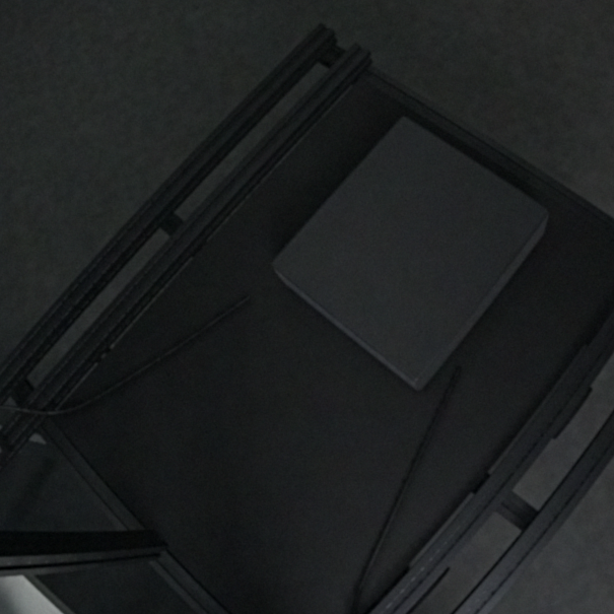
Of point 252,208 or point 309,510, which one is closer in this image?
point 309,510

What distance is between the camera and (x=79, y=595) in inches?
61.29

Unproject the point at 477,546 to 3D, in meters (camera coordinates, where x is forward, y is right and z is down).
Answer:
(1.404, 0.368, 0.541)

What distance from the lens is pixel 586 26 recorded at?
169.5cm

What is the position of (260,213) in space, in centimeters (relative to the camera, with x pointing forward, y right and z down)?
(91.7, -6.5, -12.8)

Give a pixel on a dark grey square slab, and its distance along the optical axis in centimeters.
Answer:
(425, 259), 77.4 centimeters

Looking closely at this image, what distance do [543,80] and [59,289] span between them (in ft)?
4.823

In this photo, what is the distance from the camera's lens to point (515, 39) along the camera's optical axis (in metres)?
1.733

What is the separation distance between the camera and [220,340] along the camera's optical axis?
87.7cm

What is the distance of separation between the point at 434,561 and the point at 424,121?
1.906 feet

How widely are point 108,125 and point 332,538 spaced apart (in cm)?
157.0

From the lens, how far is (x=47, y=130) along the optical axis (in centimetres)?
200.0

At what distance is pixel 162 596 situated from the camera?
1.517 meters

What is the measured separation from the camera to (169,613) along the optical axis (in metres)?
1.501

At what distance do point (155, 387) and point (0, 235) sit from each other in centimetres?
131.6

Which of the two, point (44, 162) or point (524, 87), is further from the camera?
point (44, 162)

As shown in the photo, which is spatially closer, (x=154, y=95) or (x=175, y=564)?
(x=175, y=564)

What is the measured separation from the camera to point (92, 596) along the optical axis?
1550 mm
